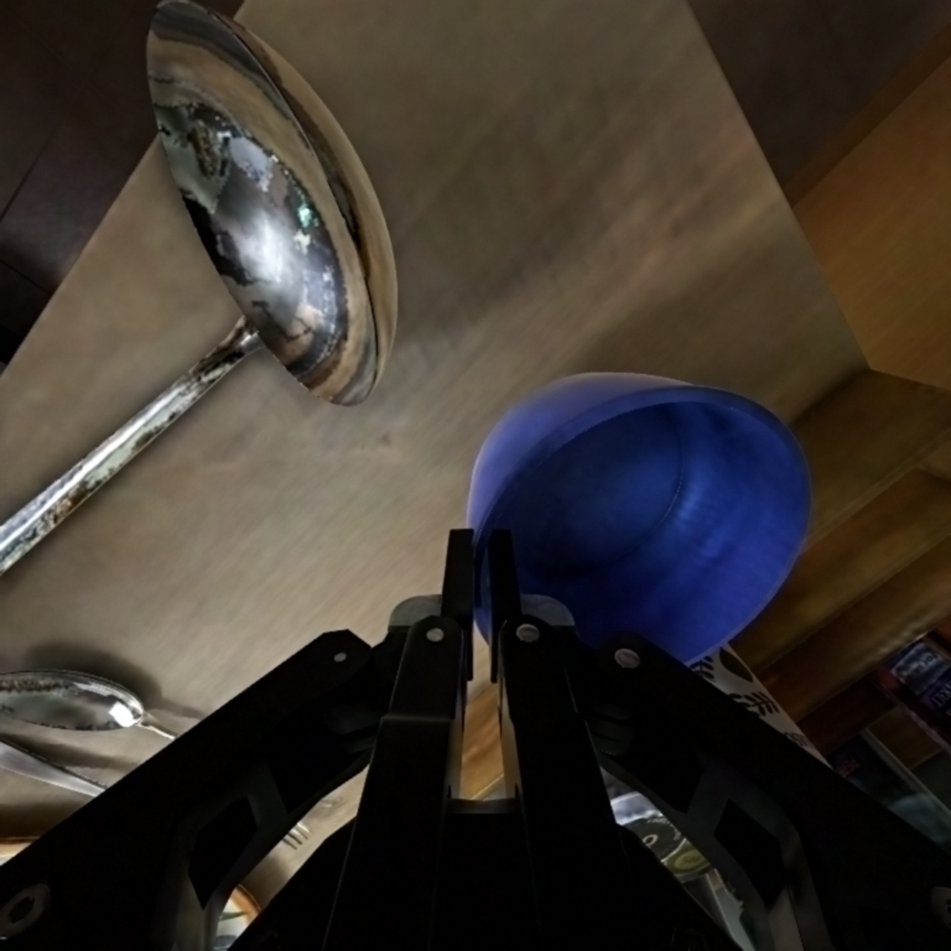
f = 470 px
In this image, the spoon at (35, 689) sits on the gripper's left.
In this image, the ladle at (277, 141) sits on the gripper's left.
The along-axis distance from the fingertips to the ladle at (277, 141) works out to 2 inches.
